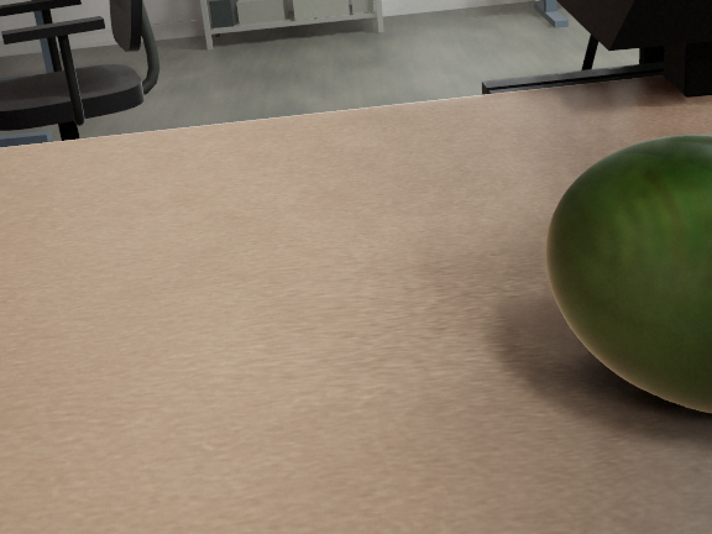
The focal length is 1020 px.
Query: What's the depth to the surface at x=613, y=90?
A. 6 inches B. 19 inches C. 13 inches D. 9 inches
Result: B.
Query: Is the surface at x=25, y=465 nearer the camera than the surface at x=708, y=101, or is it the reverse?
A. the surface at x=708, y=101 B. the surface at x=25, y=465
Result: B.
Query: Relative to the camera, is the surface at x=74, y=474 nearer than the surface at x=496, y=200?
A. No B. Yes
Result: B.
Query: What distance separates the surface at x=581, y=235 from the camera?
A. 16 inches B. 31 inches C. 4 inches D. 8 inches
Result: D.
